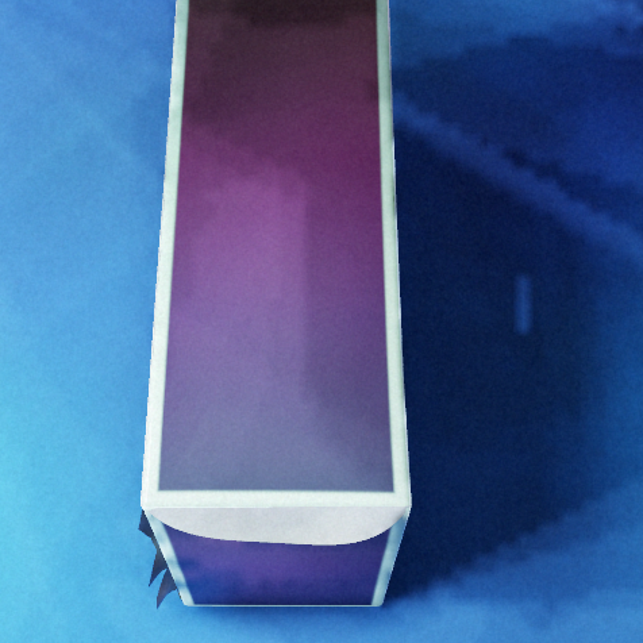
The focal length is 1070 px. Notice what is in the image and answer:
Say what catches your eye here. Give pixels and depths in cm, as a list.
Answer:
- purple box [301, 443]: 15.0 cm

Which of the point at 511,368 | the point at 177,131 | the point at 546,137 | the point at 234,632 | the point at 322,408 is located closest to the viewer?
the point at 322,408

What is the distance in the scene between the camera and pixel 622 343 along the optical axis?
22.6 cm

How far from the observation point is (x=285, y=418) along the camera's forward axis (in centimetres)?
15.2

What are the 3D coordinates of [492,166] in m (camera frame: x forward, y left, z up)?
(0.246, -0.039, 0.036)

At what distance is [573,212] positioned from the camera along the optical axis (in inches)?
9.49

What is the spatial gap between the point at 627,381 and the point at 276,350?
0.10 m

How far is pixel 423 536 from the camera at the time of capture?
0.680ft

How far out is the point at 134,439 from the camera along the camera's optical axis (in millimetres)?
215

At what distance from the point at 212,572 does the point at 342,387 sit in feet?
0.14

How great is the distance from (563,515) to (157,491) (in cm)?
9.5

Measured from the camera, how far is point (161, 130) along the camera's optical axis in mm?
250

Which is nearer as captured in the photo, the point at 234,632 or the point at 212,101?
the point at 212,101

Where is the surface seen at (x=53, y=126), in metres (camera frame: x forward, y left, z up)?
(0.250, 0.063, 0.046)

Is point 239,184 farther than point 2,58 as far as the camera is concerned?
No

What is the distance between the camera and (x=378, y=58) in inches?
7.17

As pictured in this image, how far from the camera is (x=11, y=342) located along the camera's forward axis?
0.22 metres
